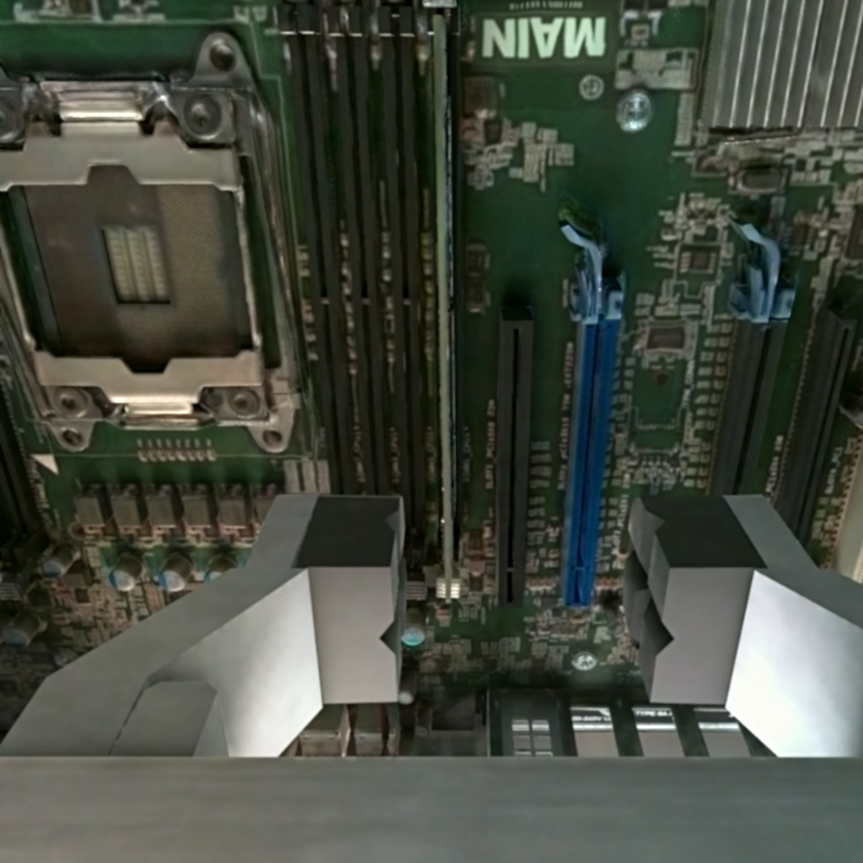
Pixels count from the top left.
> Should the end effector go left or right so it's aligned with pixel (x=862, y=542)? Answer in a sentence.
It's right for pixel (x=862, y=542).
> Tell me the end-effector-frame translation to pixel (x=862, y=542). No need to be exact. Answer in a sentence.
You'd move 11 cm to the right, 7 cm down and 10 cm forward.
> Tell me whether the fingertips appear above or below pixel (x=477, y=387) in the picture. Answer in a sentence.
The fingertips appear below pixel (x=477, y=387) in the picture.
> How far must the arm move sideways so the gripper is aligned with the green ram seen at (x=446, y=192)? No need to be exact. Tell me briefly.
About 1 cm to the left, I think.
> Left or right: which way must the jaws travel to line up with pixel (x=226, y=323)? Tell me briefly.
Looks like left.
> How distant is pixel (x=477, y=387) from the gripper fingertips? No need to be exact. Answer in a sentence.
It's 12 cm.
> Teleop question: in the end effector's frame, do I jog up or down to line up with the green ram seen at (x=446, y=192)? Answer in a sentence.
Move the gripper up.
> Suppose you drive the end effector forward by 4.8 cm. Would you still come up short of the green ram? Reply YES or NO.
YES
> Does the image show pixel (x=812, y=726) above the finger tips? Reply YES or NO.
NO.
